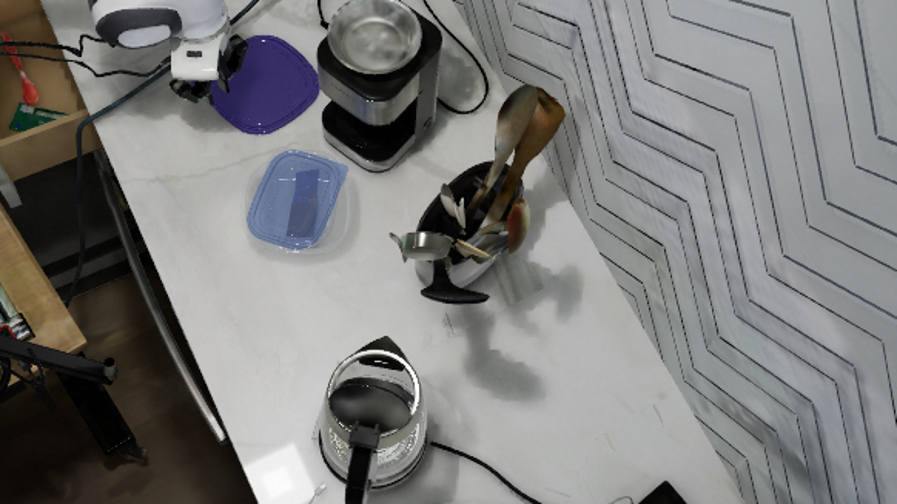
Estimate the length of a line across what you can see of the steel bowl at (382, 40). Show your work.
Actual span ≈ 13.8 cm
Edge pixels: (327, 34), (422, 34)
Span in the image = 422 − 327 = 95 px
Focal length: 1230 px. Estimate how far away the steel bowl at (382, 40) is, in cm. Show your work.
Distance = focal length × actual span / span in the image = 1230 × 13.8 / 95 = 178.7 cm
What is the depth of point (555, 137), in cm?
197.0
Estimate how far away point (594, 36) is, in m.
1.673
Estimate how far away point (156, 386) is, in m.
2.712
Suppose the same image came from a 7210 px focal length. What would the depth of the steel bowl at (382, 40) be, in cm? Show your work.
Distance = focal length × actual span / span in the image = 7210 × 13.8 / 95 = 1047.3 cm
